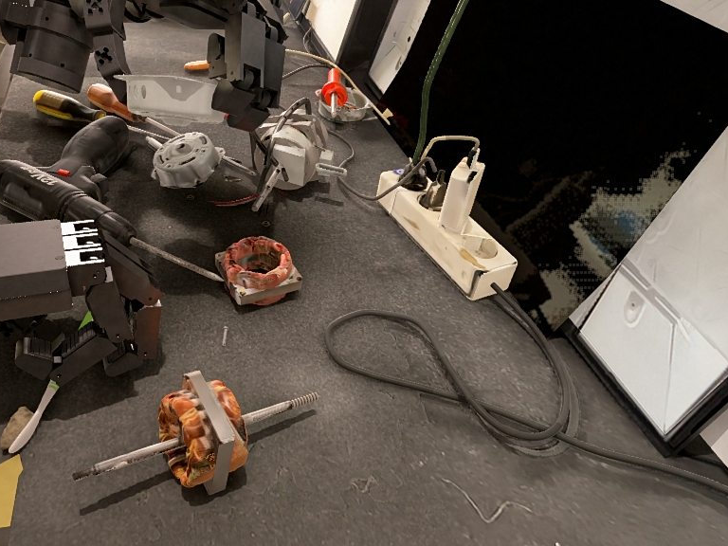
Query: From the camera's point of view, how much farther is the motor component located at <296, 149> than point <104, 345>? Tell me briefly.
Result: About 0.265m further away.
Query: From the camera's point of view, how much farther is the black cordless drill located at <62, 197> than the power cord located at <489, 419>? Tell me briefly.
Result: About 0.094m further away.
Query: From the camera's point of view, how much farther is the white power strip located at <475, 245> than point <656, 205>? Tell me briefly.
Result: About 0.136m further away.
Query: From the camera's point of view, how much farther is point <482, 192> than point <718, 375>? Tell me briefly.
Result: About 0.251m further away.
Query: From the camera's point of view, how much farther is point <179, 167> than point <64, 367>? Tell me briefly.
Result: About 0.268m further away.
